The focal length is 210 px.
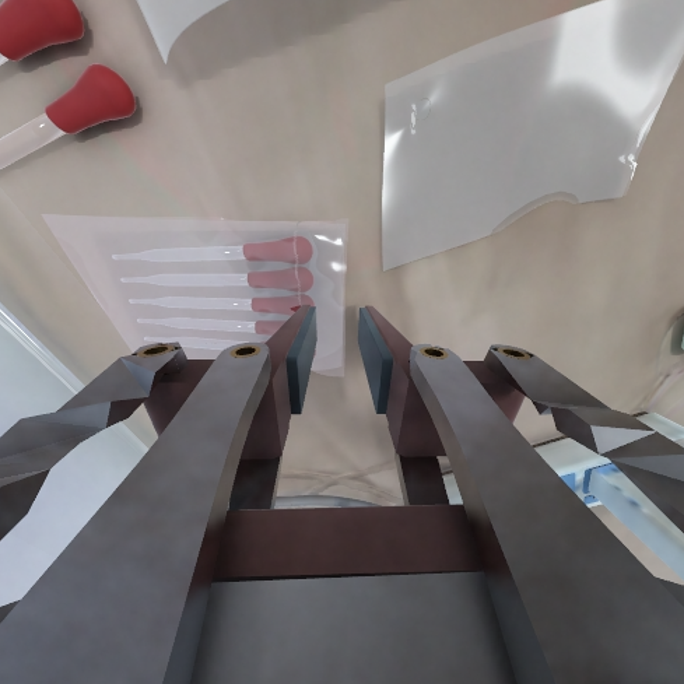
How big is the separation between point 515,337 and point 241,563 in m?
0.199

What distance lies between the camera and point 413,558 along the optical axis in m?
0.018

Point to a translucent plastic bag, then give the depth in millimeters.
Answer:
(571, 95), 102 millimeters

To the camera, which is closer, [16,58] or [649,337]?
[16,58]

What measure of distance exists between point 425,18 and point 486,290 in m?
0.133

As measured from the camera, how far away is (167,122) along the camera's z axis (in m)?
0.107

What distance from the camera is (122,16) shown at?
0.307 ft

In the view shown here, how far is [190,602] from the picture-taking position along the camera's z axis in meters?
0.013

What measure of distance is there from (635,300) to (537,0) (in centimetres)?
18.1

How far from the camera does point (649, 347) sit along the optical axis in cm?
16.4

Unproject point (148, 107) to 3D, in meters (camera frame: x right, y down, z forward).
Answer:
(-0.094, -0.113, 0.105)

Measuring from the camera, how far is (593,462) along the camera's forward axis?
0.173 meters

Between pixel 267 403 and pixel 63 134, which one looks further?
pixel 63 134

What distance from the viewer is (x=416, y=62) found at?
0.331ft

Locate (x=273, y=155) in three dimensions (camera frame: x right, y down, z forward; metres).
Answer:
(-0.036, -0.097, 0.113)

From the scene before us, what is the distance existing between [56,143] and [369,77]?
0.523ft

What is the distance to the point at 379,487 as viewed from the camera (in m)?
0.222
